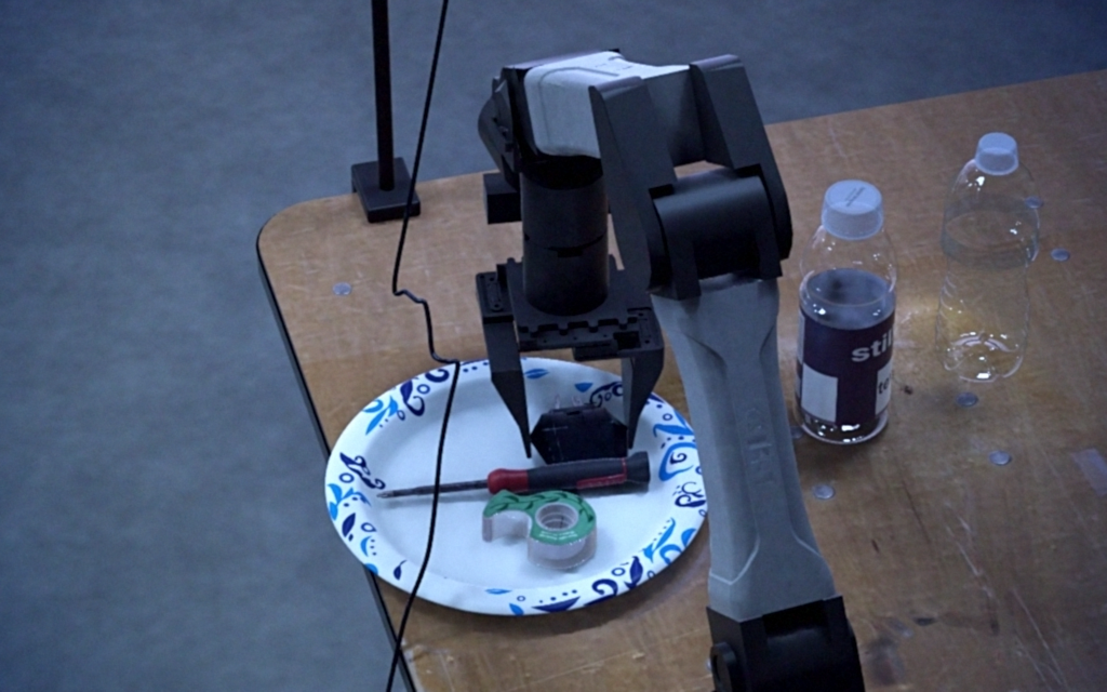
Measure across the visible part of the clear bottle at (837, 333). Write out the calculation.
Physical size ~ 6.4 cm
Endpoints: (797, 331), (893, 336)
Size in pixels = sqrt((893 - 797)**2 + (336 - 331)**2) = 96 px
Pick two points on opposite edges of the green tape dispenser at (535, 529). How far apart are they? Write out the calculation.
Physical size ~ 7.6 cm
Endpoints: (482, 528), (596, 531)
Size in pixels = sqrt((596 - 482)**2 + (531 - 528)**2) = 114 px
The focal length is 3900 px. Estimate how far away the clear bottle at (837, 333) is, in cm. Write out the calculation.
Depth = focal length * physical size / size in pixels = 3900 * 6.4 / 96 = 260.0 cm
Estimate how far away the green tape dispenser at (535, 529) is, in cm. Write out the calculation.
Depth = focal length * physical size / size in pixels = 3900 * 7.6 / 114 = 260.0 cm
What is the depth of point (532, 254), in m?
2.564
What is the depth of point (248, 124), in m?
4.176
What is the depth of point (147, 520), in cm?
369.5
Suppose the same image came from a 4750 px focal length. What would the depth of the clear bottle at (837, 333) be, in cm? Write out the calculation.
Depth = focal length * physical size / size in pixels = 4750 * 6.4 / 96 = 316.7 cm
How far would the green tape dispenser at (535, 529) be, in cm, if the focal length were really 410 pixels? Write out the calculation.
Depth = focal length * physical size / size in pixels = 410 * 7.6 / 114 = 27.3 cm
